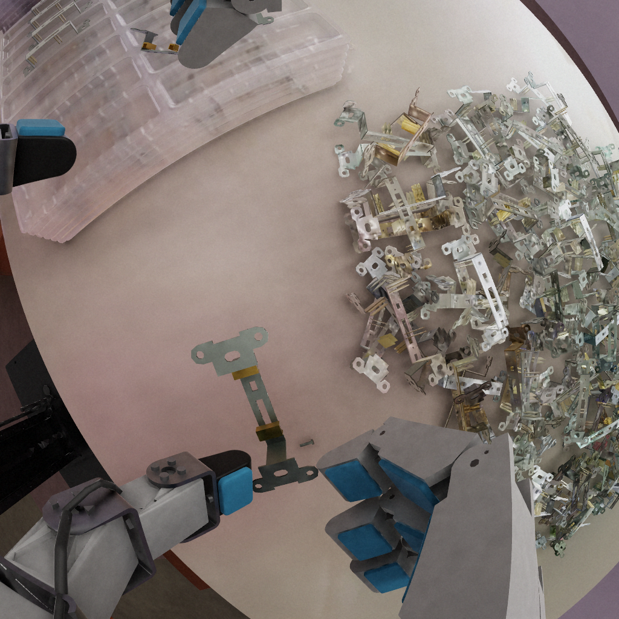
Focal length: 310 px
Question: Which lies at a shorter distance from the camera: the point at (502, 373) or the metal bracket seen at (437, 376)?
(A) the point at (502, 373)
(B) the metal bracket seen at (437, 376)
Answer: (B)

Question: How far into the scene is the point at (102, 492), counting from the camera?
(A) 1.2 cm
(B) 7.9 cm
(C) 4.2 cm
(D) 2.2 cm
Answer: (B)

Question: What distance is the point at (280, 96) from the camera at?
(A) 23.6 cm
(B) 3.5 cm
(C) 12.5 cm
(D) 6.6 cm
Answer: (A)

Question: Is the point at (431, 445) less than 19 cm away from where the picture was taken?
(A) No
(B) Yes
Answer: (B)

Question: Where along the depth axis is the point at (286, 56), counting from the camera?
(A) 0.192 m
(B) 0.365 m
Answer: (A)

